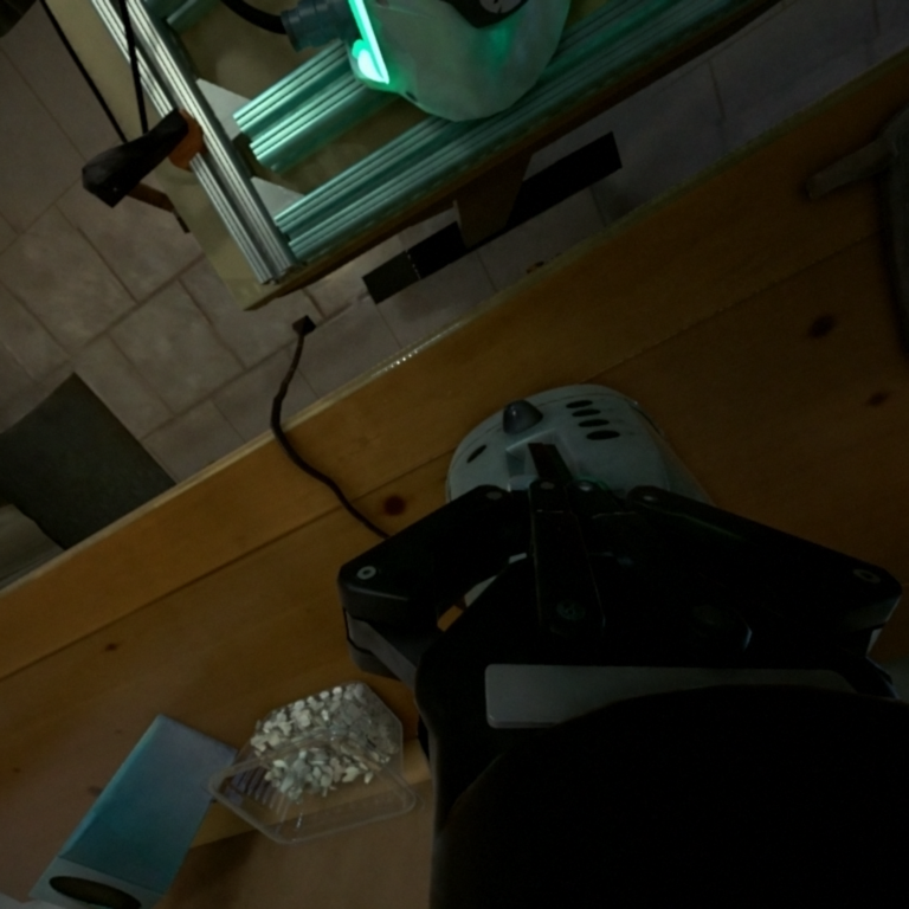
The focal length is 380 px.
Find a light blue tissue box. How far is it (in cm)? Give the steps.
Position in the image: (152, 827)
Edges: (98, 798), (183, 859)
Apparent size = √((183 − 98)² + (859 − 798)²) = 105 px
Actual size ≈ 10.8 cm
Depth = focal length × actual size / apparent size = 380 × 10.8 / 105 = 39.1 cm
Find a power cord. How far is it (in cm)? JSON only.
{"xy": [301, 329], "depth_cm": 49.3}
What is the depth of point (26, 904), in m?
0.73
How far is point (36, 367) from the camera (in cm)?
126.0
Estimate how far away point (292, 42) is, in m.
0.27
